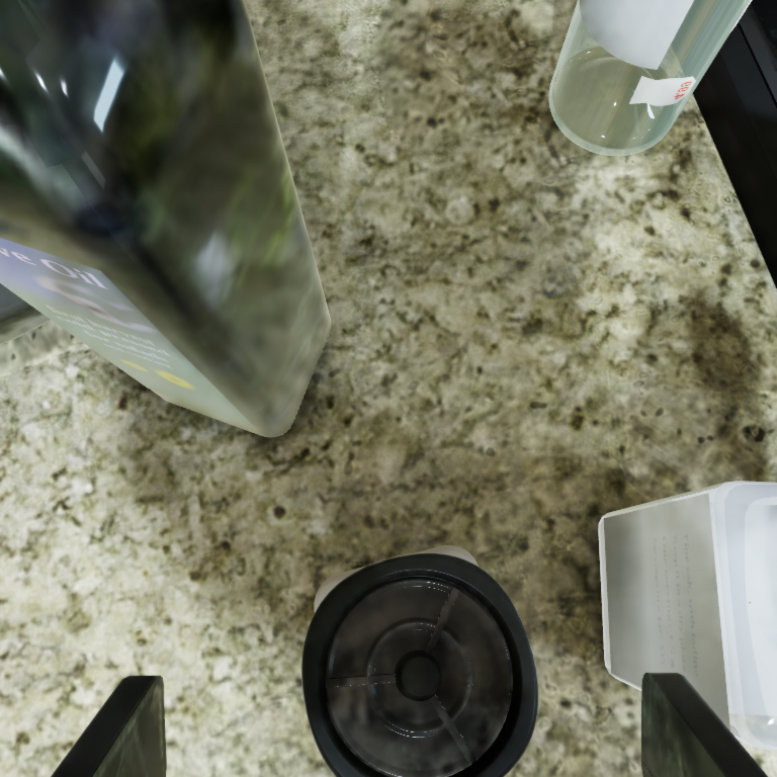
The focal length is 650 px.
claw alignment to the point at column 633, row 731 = Right 10.7 cm, down 10.5 cm
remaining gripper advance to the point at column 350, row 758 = 0.6 cm
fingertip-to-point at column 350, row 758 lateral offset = Left 1.1 cm
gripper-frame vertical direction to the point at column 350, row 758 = Down
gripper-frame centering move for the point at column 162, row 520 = Left 11.3 cm, down 1.8 cm
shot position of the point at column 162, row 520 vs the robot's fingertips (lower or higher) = Higher
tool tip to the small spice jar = 1.2 cm
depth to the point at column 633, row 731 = 29.2 cm
